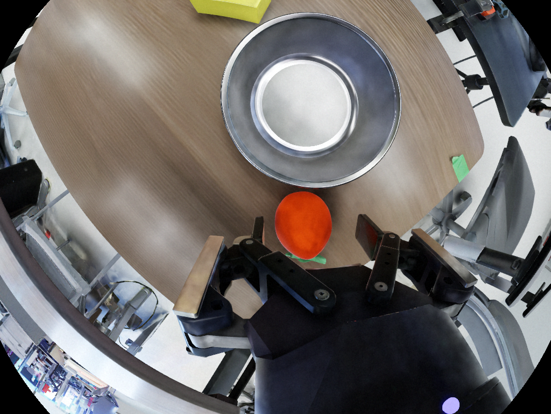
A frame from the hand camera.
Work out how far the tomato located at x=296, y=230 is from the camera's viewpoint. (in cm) Estimated at 15 centimetres.
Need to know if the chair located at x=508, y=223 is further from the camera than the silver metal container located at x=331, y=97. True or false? true
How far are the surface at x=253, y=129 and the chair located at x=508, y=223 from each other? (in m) Estimated: 0.96 metres.
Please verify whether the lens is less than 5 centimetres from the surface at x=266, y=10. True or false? false
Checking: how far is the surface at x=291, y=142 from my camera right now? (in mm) The camera is 169 millimetres from the surface at x=291, y=142.
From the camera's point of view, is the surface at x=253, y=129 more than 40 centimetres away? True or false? false
